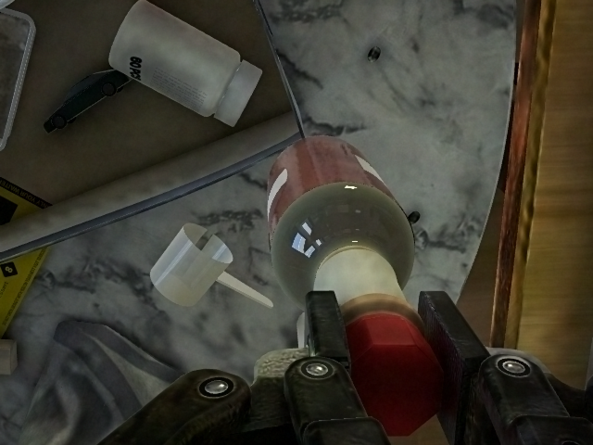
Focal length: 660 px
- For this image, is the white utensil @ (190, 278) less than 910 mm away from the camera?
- yep
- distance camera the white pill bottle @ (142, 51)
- Around 429 mm.
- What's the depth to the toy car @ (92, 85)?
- I'd say 458 mm.
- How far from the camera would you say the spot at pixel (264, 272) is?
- Its depth is about 538 mm.
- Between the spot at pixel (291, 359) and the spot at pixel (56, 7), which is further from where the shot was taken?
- Probably the spot at pixel (56, 7).
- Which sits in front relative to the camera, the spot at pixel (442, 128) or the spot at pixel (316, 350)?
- That's the spot at pixel (316, 350).
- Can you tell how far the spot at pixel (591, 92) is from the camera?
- 529 mm or so.
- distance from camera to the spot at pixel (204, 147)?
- The camera is 493 mm from the spot at pixel (204, 147).
